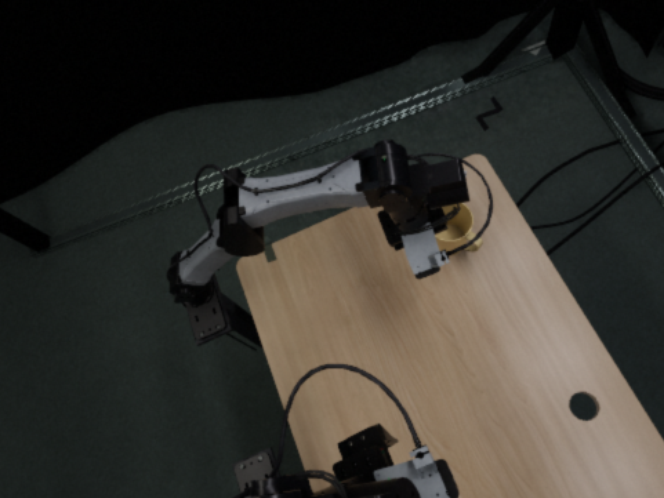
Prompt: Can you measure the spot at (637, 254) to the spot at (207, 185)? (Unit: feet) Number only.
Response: 4.8

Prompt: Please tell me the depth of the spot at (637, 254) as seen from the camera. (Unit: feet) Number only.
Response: 5.4

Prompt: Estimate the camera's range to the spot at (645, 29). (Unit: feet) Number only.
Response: 5.9

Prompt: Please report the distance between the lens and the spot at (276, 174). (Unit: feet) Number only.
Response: 6.4

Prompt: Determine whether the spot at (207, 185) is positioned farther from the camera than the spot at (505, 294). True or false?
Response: true

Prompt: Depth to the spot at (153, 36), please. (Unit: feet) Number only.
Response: 5.8

